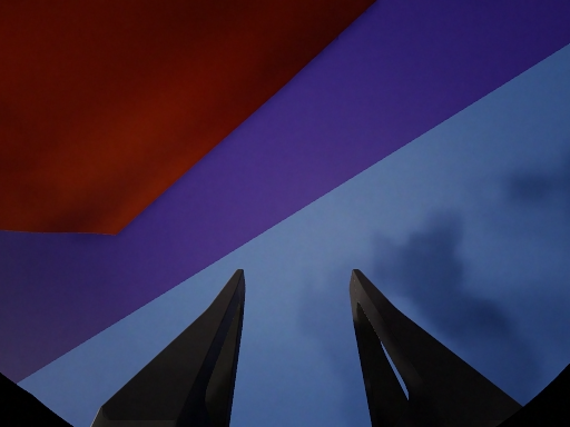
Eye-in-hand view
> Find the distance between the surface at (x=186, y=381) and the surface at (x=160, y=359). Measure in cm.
1.2 cm
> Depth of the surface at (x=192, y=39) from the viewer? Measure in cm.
33.7 cm
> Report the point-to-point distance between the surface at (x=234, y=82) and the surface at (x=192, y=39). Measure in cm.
9.4 cm
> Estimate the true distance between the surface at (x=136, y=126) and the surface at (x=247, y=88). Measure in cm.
17.7 cm
